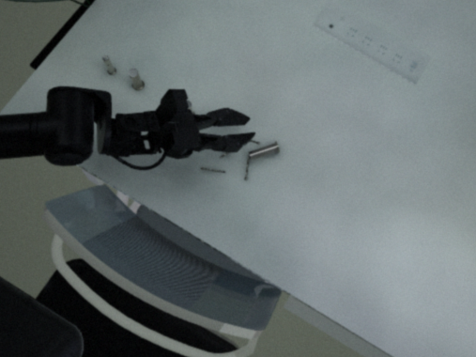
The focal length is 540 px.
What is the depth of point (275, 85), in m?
1.234
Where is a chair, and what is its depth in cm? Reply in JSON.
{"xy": [143, 268], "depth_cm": 98.8}
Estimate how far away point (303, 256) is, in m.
1.122
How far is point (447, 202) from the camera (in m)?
1.202
